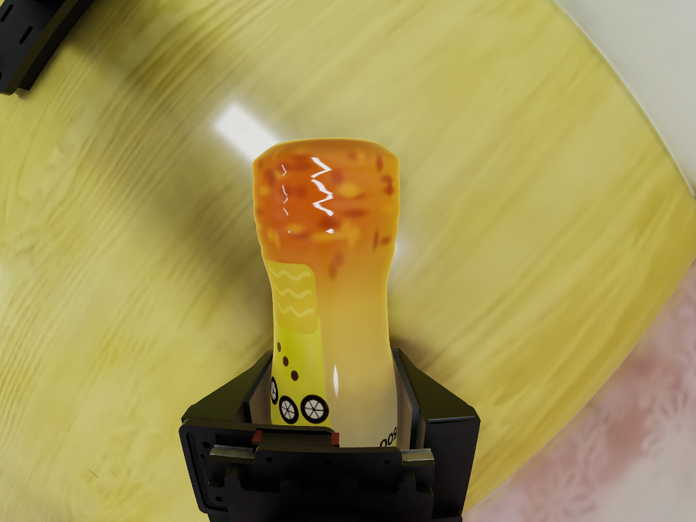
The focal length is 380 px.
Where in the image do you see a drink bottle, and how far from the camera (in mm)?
(299,221), 144 mm

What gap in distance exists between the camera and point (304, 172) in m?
0.14

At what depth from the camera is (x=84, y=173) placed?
20.9cm

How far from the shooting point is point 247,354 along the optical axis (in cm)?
23.3

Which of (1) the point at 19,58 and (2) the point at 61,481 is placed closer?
(1) the point at 19,58

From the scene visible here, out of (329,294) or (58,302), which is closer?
(329,294)

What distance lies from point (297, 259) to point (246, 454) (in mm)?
77

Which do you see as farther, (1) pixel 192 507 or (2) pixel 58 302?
(1) pixel 192 507

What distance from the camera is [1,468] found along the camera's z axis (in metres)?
0.25

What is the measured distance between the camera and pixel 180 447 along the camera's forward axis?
24.5 centimetres

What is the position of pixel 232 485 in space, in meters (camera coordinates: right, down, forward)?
(-0.040, 0.078, 0.113)

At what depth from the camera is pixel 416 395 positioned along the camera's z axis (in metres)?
0.16

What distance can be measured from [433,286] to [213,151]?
0.15 metres

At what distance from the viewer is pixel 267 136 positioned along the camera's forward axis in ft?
0.69

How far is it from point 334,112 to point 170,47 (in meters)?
0.12

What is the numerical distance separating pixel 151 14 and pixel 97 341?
22.7cm

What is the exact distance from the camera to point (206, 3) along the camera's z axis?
194mm

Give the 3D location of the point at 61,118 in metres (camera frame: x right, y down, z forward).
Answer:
(-0.199, -0.098, 0.202)
